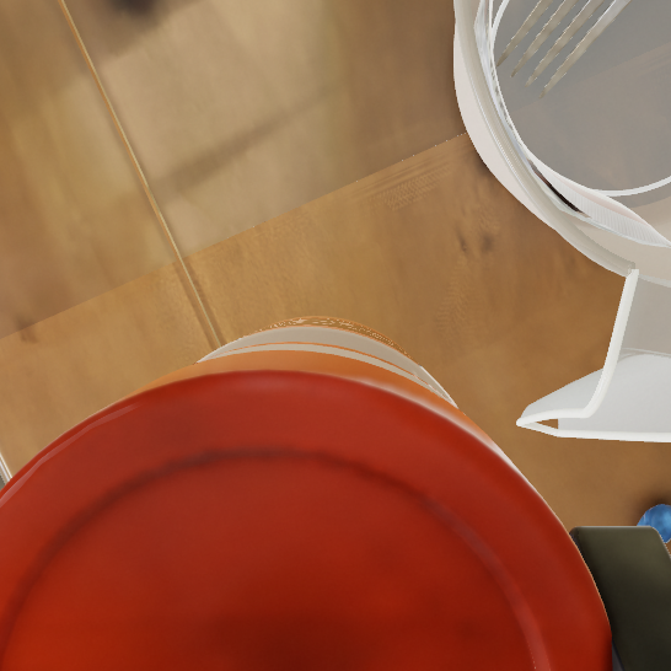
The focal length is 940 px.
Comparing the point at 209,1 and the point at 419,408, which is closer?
the point at 419,408

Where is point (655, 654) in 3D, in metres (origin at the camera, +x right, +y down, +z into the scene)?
(0.022, 0.022, 0.066)

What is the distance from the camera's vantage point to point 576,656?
6.7 cm

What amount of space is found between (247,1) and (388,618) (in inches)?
10.14

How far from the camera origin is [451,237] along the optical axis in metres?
0.301

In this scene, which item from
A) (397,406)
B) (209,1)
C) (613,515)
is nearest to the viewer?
(397,406)

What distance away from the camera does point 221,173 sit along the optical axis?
0.978ft

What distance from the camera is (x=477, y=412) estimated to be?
1.014ft

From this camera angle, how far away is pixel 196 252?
0.301 metres

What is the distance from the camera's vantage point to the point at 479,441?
6.8cm

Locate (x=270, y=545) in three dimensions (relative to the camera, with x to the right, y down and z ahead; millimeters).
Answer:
(-5, 15, 68)

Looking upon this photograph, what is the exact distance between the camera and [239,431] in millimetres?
66

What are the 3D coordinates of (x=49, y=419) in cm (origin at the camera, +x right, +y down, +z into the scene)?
(-9.4, 2.8, 30.8)

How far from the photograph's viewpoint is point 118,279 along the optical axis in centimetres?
30.2

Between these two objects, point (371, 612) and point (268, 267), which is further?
point (268, 267)

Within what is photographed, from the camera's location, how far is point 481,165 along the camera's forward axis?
0.980 ft

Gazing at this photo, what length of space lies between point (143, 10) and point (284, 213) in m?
0.077

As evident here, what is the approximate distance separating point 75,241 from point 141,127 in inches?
1.67

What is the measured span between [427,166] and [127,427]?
9.59 inches

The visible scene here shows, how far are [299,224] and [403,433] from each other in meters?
0.238

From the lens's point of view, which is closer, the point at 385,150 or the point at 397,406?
the point at 397,406

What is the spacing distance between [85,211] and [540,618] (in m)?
0.258

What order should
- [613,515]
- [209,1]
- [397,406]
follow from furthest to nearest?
[613,515]
[209,1]
[397,406]
